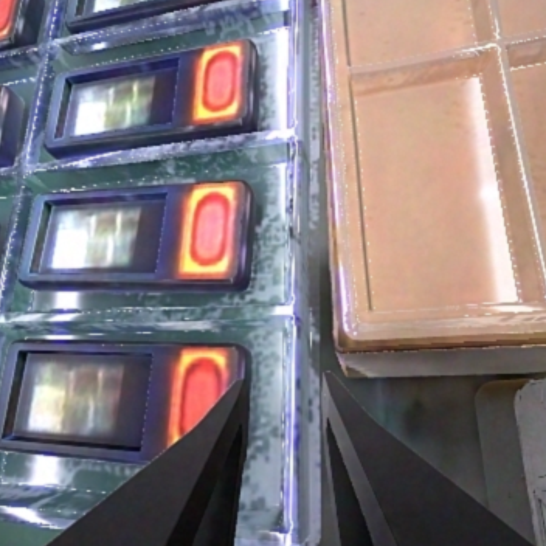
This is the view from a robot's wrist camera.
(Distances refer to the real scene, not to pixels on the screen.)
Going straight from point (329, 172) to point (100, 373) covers 18 cm.
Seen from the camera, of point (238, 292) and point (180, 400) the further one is point (238, 292).
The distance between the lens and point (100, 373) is 15 cm.
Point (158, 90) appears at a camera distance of 21 cm.
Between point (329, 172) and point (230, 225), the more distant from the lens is point (329, 172).
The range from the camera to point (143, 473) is 6 cm.
